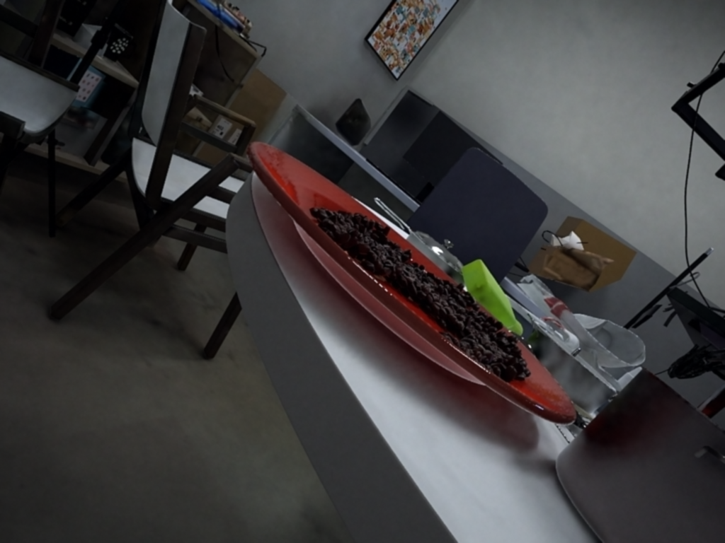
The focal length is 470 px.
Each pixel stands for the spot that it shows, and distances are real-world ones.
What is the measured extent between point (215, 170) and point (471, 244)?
44.50 inches

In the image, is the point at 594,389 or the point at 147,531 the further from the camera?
the point at 147,531

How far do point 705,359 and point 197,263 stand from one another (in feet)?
5.717

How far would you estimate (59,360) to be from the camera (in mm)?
1068

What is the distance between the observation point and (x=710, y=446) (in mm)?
184

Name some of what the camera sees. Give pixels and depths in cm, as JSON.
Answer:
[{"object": "chair", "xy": [180, 182], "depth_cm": 144.8}]

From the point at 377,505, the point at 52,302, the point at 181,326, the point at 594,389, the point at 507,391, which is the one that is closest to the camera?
the point at 377,505

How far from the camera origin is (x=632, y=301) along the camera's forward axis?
2.460 m

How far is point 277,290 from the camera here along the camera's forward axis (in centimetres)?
20.0

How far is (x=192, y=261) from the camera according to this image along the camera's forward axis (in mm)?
1948

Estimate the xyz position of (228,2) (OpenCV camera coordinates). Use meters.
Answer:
(-0.495, -0.993, 1.747)

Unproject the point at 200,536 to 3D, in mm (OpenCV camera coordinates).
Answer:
(-324, 529, 946)

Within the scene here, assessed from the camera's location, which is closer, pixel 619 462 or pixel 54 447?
pixel 619 462

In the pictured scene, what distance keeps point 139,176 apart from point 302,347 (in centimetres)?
132.7

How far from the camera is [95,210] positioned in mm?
1748

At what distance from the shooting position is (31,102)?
106.5cm

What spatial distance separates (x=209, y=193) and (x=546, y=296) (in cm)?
82.4

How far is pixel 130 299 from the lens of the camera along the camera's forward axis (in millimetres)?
1441
